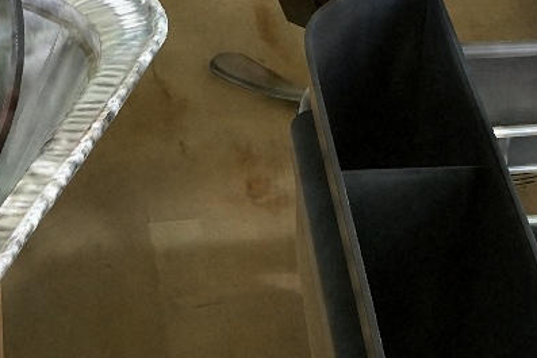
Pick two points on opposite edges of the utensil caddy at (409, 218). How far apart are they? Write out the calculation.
Real span ≈ 6.9 cm
Endpoints: (309, 256), (512, 181)
Apparent span = √((512 − 309)² + (256 − 181)²) = 216 px
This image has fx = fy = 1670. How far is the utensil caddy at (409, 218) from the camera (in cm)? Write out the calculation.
Depth = focal length × real span ÷ apparent span = 1670 × 6.9 ÷ 216 = 53.3 cm
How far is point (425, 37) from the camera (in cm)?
61.9
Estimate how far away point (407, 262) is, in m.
0.546
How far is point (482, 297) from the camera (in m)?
0.529
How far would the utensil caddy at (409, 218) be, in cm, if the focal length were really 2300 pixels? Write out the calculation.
Depth = focal length × real span ÷ apparent span = 2300 × 6.9 ÷ 216 = 73.5 cm
